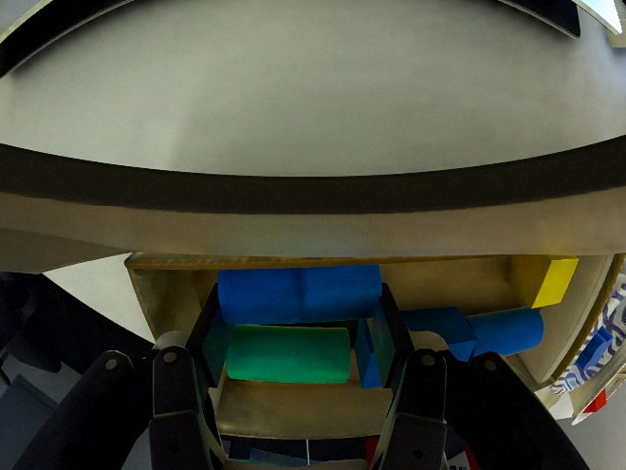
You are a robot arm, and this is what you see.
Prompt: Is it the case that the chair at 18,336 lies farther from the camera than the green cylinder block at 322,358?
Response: yes

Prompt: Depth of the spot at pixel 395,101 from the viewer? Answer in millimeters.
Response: That's 100 millimeters.

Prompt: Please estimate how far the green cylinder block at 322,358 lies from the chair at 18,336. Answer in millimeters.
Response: Roughly 1131 millimeters.

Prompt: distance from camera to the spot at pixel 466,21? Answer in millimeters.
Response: Its depth is about 83 millimeters.

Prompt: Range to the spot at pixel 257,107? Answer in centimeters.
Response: The camera is 10.1 centimeters from the spot at pixel 257,107.

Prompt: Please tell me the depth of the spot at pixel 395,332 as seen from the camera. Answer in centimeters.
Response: 7.9 centimeters from the camera.

